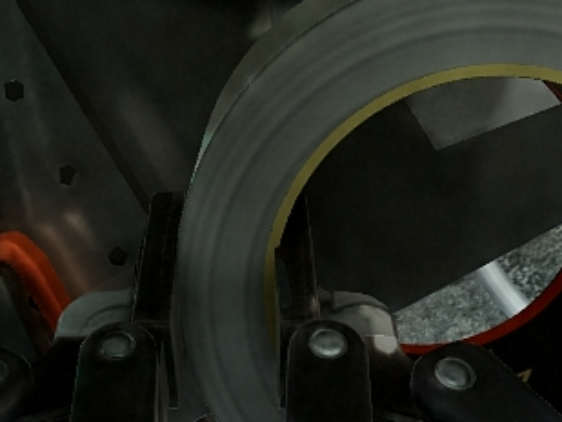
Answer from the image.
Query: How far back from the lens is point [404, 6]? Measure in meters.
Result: 0.136 m or so.
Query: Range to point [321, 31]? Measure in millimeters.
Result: Its depth is about 137 mm.
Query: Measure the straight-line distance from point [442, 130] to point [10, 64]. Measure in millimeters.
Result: roughly 115 mm
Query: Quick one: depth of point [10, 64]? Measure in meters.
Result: 0.210 m, roughly.
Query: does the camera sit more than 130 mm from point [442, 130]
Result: yes
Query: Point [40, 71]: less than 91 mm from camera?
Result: no
